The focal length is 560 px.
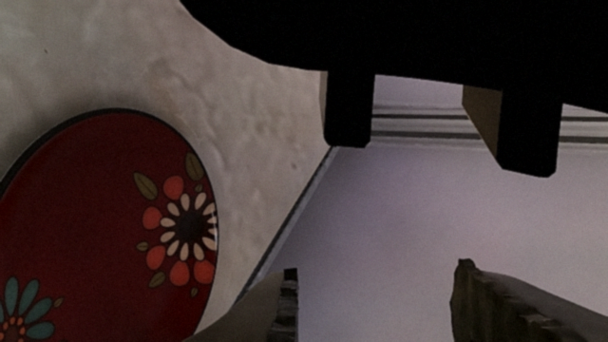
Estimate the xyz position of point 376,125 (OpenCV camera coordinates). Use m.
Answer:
(0.082, -0.051, 0.629)

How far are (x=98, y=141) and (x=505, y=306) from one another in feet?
0.813

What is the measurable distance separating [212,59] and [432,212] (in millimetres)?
274

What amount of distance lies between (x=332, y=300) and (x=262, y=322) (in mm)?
434

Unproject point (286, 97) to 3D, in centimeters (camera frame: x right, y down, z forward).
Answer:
(-1.5, -6.1, 46.2)

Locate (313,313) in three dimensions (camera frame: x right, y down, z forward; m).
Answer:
(0.009, 0.125, 0.485)

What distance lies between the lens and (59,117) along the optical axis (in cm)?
27.6

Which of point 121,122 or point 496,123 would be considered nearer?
point 496,123

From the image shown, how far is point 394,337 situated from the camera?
44.4cm

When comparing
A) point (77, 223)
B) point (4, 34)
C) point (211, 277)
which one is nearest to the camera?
point (4, 34)

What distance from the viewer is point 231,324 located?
0.221ft

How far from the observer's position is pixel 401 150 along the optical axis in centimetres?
62.8

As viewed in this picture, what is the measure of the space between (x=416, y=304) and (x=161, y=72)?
0.279 metres

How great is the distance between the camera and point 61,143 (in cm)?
26.0

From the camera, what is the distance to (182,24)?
349 millimetres

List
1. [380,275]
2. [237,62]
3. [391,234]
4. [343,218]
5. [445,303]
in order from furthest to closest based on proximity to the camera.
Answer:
[343,218]
[391,234]
[380,275]
[445,303]
[237,62]

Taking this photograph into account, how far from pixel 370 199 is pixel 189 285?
0.893 ft

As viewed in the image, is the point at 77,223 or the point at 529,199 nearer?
the point at 77,223

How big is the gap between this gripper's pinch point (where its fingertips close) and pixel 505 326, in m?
0.032

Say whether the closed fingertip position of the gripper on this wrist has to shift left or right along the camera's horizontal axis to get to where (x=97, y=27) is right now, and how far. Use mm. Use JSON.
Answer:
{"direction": "left", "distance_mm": 122}

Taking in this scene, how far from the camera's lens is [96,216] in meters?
0.293

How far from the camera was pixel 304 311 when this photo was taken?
1.609ft

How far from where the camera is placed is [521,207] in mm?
512

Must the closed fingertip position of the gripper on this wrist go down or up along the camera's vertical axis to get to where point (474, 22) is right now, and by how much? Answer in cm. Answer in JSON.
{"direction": "up", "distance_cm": 3.0}

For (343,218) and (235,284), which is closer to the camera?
(235,284)

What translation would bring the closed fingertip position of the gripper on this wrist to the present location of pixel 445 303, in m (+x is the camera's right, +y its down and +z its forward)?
(0.102, 0.084, 0.350)
